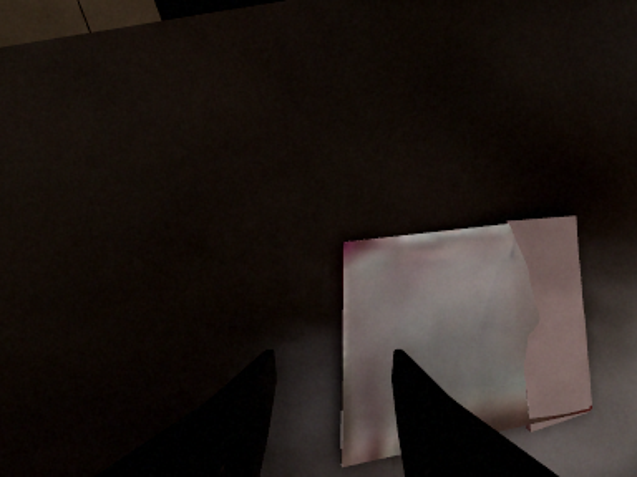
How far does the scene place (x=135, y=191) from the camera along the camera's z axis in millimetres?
156

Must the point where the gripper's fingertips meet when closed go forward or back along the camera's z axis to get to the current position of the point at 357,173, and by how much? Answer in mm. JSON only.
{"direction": "forward", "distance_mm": 63}

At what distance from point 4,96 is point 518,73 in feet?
0.896

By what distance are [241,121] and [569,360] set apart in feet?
0.809

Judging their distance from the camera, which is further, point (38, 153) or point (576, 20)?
point (576, 20)

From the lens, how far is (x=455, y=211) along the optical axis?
0.570 feet

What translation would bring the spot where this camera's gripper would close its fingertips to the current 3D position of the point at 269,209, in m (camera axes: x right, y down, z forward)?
(-0.031, -0.060, 0.058)

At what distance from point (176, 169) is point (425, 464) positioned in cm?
15.9

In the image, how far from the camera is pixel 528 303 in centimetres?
17.2

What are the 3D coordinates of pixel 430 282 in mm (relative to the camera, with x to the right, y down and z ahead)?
(66, 25, 167)

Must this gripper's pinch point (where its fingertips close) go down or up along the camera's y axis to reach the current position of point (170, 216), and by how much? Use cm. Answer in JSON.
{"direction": "up", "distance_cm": 5.5}

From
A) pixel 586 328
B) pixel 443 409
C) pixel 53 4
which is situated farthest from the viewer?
pixel 53 4

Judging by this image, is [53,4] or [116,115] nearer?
[116,115]

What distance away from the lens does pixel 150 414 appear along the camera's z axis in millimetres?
156

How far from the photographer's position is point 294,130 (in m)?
0.164

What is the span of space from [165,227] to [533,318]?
21.7 cm

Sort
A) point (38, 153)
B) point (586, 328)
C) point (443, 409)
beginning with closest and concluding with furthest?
point (443, 409)
point (38, 153)
point (586, 328)

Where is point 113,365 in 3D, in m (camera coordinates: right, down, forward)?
(-0.095, 0.060, 0.155)

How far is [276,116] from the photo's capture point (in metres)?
0.163

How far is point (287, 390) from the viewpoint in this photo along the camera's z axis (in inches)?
6.41

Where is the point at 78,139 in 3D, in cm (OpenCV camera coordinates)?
(-10.9, -4.6, 15.4)

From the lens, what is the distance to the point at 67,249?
15.3 cm

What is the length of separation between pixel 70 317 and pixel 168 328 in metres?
0.041

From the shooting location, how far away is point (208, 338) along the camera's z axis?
0.159m

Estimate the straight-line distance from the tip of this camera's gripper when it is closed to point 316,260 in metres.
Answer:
0.068

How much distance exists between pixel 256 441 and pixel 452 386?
0.129 metres

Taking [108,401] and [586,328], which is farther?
[586,328]
